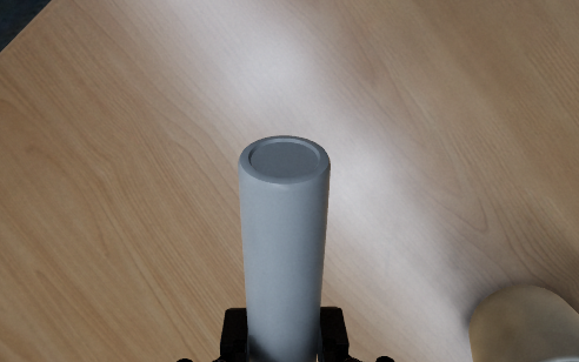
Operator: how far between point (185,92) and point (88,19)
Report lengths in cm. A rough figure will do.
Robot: About 8 centimeters apart.
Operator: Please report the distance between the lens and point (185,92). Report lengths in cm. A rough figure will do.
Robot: 34 centimeters, roughly.
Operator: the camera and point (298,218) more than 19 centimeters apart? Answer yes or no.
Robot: No
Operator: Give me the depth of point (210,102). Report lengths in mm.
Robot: About 334 millimeters from the camera.
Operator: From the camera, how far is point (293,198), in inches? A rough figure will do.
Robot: Roughly 5 inches from the viewpoint.
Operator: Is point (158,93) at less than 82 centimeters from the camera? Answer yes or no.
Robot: Yes
